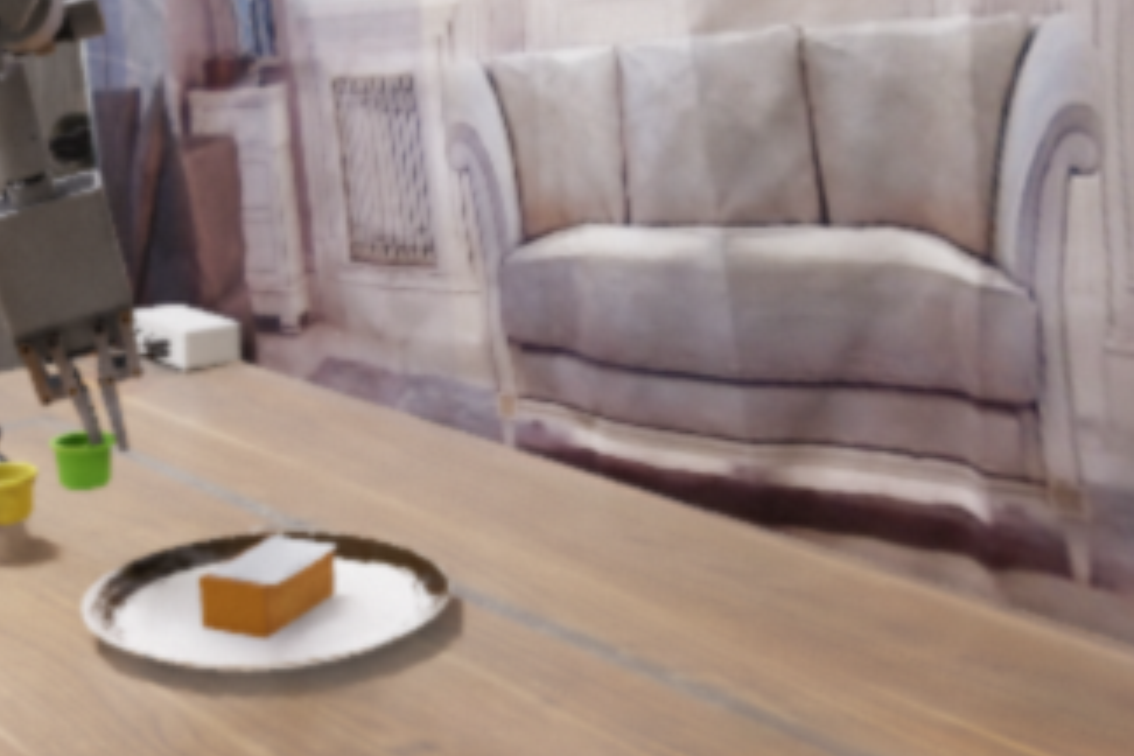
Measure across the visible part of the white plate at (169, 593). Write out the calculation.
Actual size ≈ 26.0 cm
Edge pixels: (84, 600), (448, 600)
Size in the image = 448 - 84 = 364 px
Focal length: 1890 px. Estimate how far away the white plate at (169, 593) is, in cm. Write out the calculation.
Depth = focal length * actual size / size in the image = 1890 * 26.0 / 364 = 135.0 cm
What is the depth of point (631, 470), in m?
1.61
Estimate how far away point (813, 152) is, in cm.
142.2
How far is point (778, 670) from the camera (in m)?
1.23
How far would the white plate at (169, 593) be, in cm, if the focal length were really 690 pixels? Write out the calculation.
Depth = focal length * actual size / size in the image = 690 * 26.0 / 364 = 49.3 cm
